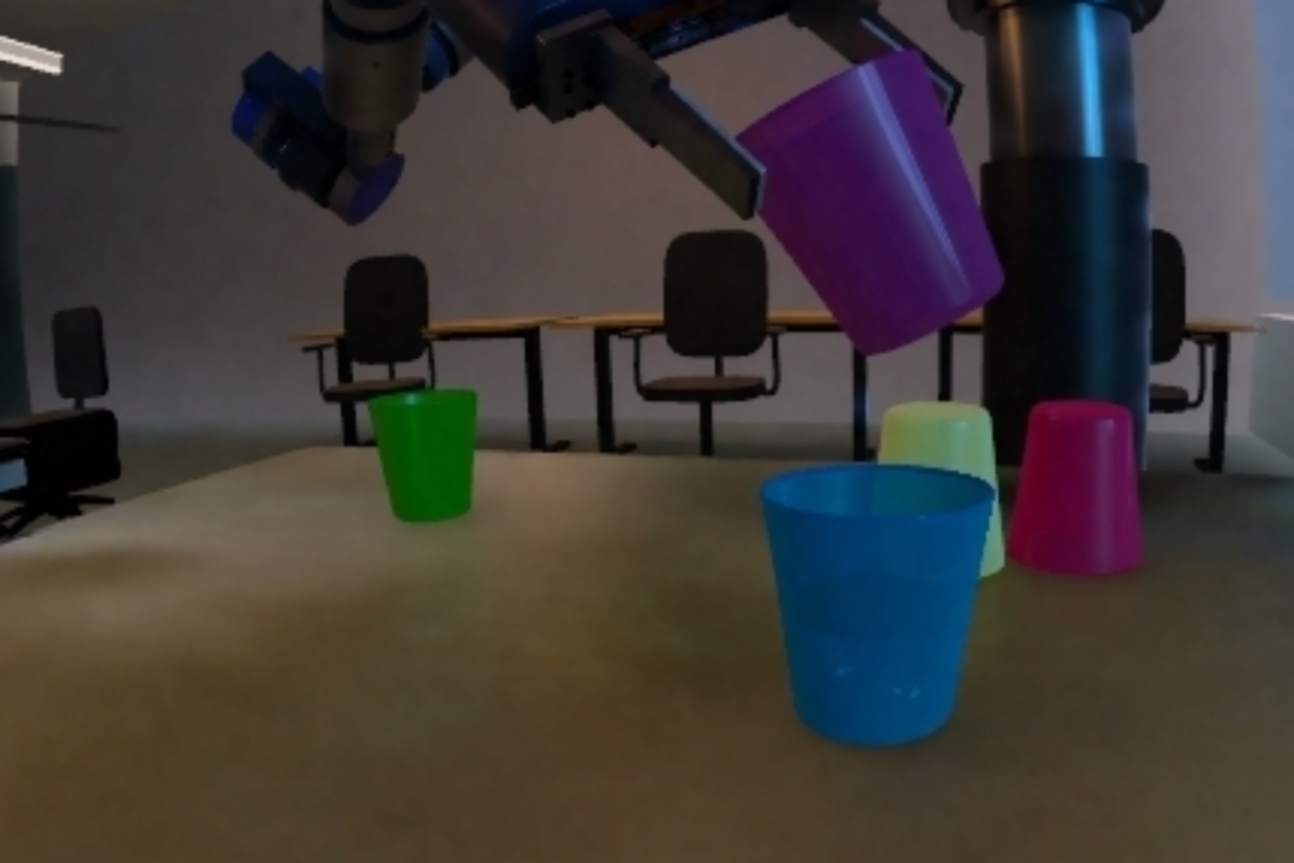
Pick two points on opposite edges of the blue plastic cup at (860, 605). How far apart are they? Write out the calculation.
Real size: about 6.3 cm
Endpoints: (778, 605), (971, 605)
Size in pixels = 971 - 778 = 193 px
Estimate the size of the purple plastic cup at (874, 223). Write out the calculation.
Real size: about 8.5 cm
Endpoints: (820, 83), (919, 340)
Size in pixels = sqrt((919 - 820)^2 + (340 - 83)^2) = 275 px
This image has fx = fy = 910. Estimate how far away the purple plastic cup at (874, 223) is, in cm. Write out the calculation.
Distance from the camera = focal length * real size / size in pixels = 910 * 8.5 / 275 = 28.1 cm
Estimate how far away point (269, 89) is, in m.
0.612
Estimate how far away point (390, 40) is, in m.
0.486
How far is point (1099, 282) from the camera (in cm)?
70.5
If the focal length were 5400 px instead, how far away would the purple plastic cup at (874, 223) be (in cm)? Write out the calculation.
Distance from the camera = focal length * real size / size in pixels = 5400 * 8.5 / 275 = 166.9 cm
